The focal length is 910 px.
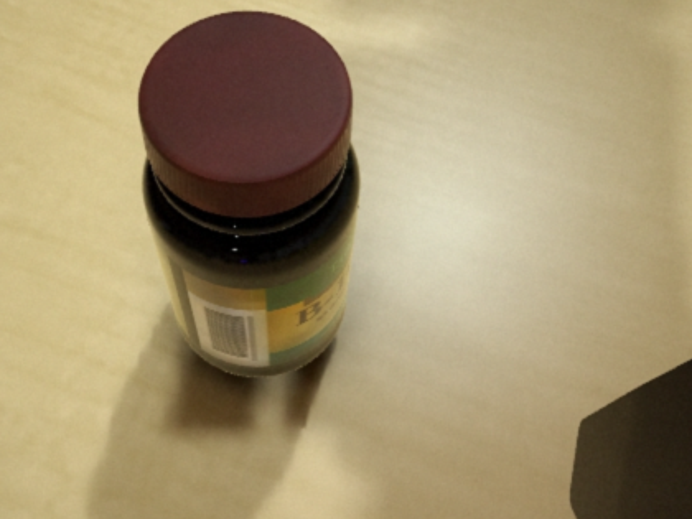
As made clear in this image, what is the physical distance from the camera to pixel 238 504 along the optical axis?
0.742ft

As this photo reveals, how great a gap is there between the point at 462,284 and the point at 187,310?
0.272 feet

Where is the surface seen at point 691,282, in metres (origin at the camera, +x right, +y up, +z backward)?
(0.097, -0.006, -0.262)

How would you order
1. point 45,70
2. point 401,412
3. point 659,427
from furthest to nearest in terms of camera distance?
point 45,70 > point 401,412 > point 659,427

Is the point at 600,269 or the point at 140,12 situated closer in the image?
the point at 600,269

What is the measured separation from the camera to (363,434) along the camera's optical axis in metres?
0.236

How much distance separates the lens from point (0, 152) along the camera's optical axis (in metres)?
0.269

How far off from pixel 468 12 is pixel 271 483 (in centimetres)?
16.7

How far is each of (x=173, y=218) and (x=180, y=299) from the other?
34mm

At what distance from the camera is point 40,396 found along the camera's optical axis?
0.773 feet

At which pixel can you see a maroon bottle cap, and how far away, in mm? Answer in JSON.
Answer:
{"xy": [272, 74], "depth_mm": 169}

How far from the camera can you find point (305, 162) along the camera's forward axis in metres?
0.161

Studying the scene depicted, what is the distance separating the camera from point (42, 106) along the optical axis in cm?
27.7

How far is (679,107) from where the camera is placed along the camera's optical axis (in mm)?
289

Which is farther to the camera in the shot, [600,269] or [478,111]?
[478,111]

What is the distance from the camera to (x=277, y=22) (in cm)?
17.5

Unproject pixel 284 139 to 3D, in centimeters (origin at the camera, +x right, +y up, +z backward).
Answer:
(-1.1, 2.2, -16.3)

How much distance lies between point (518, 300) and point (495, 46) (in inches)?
3.52
